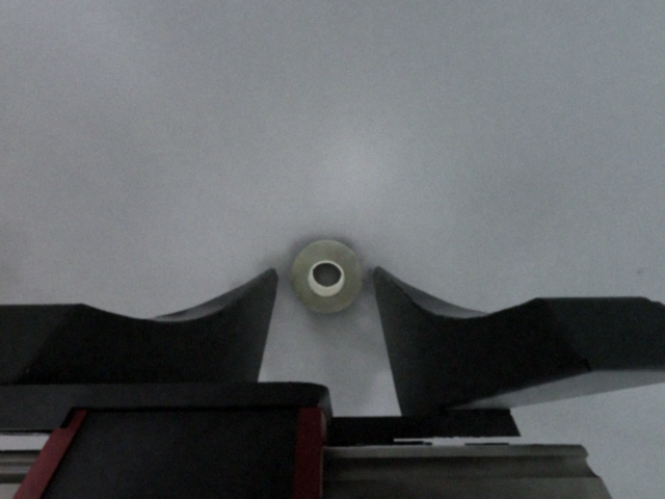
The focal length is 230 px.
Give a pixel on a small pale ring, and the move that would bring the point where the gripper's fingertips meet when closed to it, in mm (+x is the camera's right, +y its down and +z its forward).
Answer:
(345,288), offset (14, 16, 6)

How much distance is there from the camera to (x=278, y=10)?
5.79 inches

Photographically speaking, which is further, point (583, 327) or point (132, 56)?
point (132, 56)

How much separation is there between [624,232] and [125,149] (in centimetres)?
35.3

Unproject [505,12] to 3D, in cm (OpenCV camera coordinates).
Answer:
(10.9, -14.9, 14.6)

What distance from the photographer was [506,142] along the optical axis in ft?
0.512

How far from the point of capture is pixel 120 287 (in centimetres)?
17.1

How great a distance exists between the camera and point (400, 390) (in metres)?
0.106

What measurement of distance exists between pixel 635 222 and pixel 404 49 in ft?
0.656

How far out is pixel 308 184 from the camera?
161 millimetres

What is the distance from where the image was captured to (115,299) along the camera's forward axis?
6.80 inches

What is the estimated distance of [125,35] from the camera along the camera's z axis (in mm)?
150

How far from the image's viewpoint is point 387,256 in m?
0.167

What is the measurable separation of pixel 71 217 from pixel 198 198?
0.094 meters

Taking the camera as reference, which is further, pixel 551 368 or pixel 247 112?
pixel 247 112

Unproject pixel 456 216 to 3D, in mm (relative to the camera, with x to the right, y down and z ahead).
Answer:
(87, -23, 163)

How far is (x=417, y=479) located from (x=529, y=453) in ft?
0.048
